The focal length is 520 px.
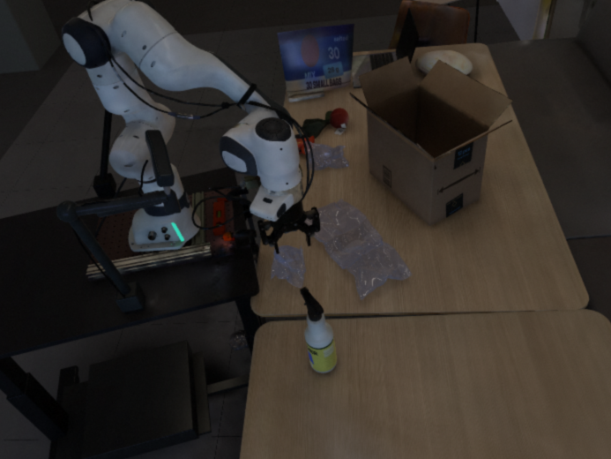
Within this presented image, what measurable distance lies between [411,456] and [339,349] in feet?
1.024

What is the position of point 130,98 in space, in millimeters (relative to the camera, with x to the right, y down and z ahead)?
(-423, -317, 1264)

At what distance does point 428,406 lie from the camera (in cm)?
121.2

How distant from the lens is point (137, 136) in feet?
4.335

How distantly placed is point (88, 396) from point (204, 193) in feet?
3.764

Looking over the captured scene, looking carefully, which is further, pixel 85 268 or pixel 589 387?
pixel 85 268

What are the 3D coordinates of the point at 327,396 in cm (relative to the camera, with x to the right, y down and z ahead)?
(5.3, 40.0, 125.8)

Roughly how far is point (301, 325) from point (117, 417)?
1211 mm

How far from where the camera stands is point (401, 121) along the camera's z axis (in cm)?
176.7

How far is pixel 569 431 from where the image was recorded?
1137 millimetres

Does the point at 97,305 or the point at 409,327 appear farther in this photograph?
the point at 97,305

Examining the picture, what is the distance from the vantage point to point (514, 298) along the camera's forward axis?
1396mm

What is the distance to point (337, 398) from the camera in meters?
1.252

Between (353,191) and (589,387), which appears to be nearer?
(589,387)

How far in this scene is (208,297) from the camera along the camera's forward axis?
58.62 inches

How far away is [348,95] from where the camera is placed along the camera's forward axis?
2212mm

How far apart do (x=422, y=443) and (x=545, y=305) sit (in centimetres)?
50.6
